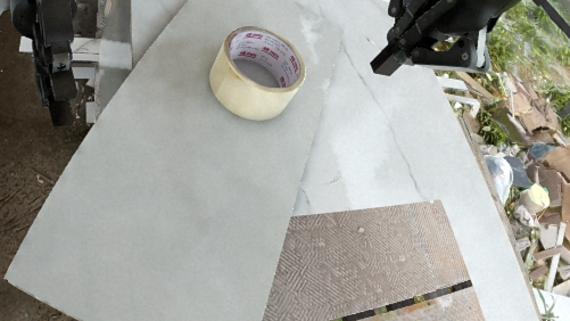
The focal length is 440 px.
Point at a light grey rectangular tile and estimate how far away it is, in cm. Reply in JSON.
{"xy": [188, 271], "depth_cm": 33.5}
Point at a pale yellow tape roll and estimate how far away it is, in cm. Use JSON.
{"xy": [238, 89], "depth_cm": 41.2}
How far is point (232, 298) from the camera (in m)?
0.34
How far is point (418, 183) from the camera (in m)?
0.55
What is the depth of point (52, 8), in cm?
32.0
